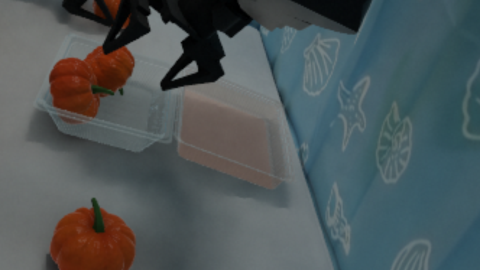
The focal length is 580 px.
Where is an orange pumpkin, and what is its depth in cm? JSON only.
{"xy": [75, 85], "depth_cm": 74.3}
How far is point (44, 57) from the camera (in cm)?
91.9
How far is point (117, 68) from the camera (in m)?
0.822
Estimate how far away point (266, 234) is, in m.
0.757
